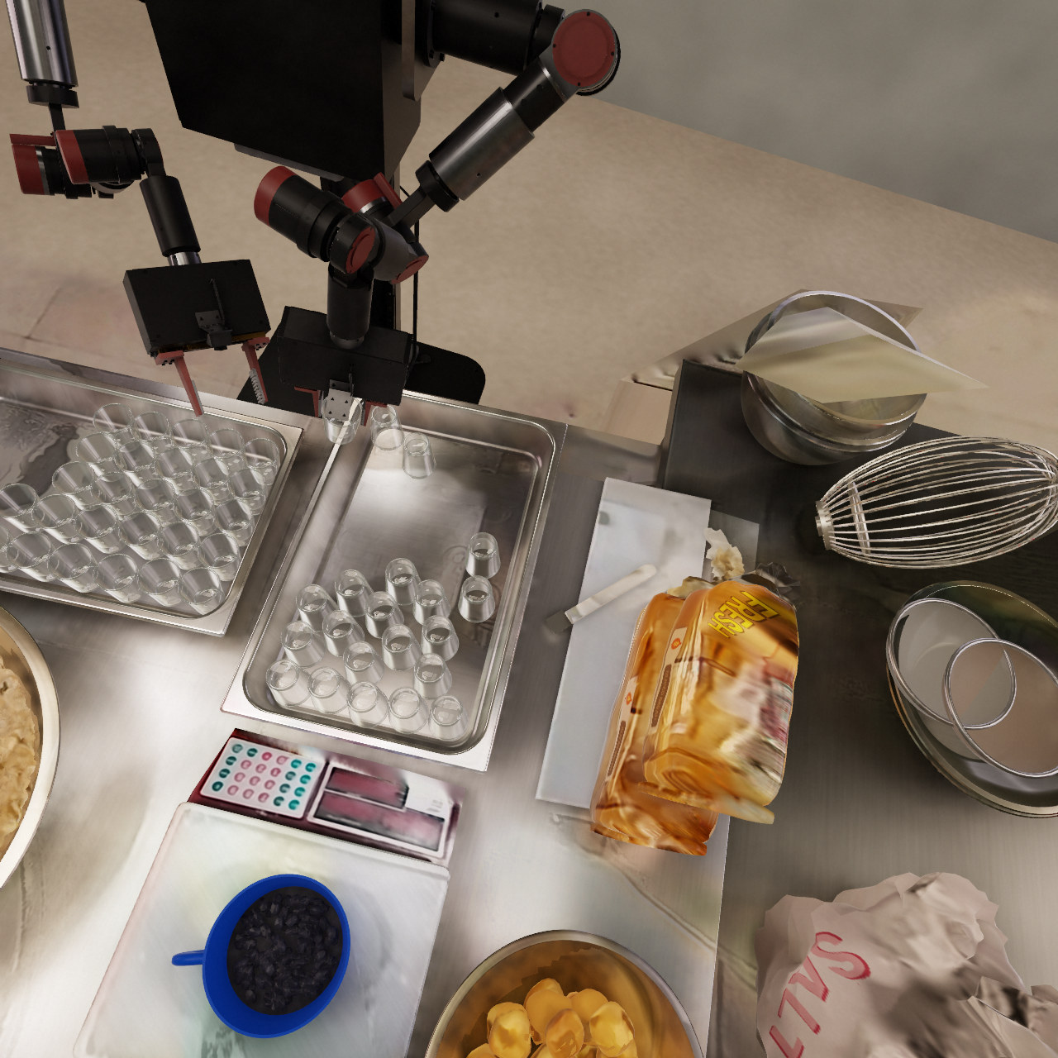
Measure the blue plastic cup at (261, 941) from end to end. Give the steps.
Physical span ≈ 13.1 cm
Opposite edges: (226, 905), (325, 1006)
Apparent span = √((325 - 226)² + (1006 - 905)²) = 141 px
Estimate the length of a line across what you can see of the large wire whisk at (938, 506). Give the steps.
Physical span ≈ 20.0 cm
Opposite edges: (929, 440), (947, 566)
Apparent span = √((947 - 929)² + (566 - 440)²) = 127 px
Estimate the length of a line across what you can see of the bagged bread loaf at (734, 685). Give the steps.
Physical span ≈ 15.2 cm
Opposite edges: (660, 670), (793, 698)
Apparent span = √((793 - 660)² + (698 - 670)²) = 136 px
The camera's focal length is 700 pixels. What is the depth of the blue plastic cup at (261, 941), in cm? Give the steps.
Distance from the camera = focal length · physical span / apparent span = 700 · 13.1 / 141 = 65.0 cm
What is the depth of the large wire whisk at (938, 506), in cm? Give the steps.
Distance from the camera = focal length · physical span / apparent span = 700 · 20.0 / 127 = 110.2 cm
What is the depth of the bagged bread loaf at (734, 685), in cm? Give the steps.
Distance from the camera = focal length · physical span / apparent span = 700 · 15.2 / 136 = 78.2 cm
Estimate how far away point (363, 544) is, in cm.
103.0
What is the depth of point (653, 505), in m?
1.133
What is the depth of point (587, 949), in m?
0.764
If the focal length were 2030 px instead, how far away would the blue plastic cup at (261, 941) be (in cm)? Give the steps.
Distance from the camera = focal length · physical span / apparent span = 2030 · 13.1 / 141 = 188.6 cm
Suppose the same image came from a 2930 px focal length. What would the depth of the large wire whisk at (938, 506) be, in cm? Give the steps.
Distance from the camera = focal length · physical span / apparent span = 2930 · 20.0 / 127 = 461.4 cm
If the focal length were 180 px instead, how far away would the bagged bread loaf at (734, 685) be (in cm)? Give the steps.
Distance from the camera = focal length · physical span / apparent span = 180 · 15.2 / 136 = 20.1 cm
